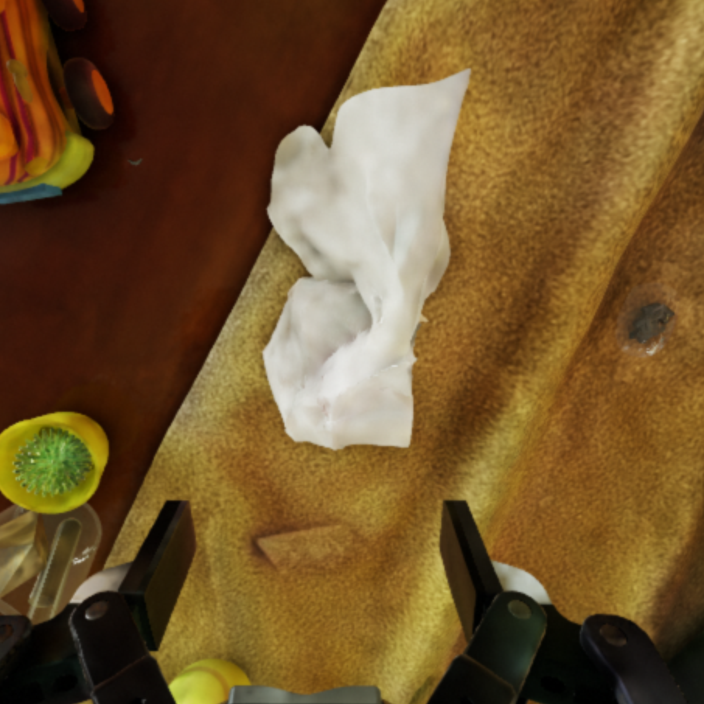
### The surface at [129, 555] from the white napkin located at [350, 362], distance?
208 mm

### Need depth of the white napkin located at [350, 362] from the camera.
227 mm

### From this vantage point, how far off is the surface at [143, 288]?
256 mm

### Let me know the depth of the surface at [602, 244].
240 mm

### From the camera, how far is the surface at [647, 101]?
233 mm

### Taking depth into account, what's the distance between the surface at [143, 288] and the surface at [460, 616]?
229 mm

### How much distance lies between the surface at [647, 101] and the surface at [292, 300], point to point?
204 mm

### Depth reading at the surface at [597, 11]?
232 mm

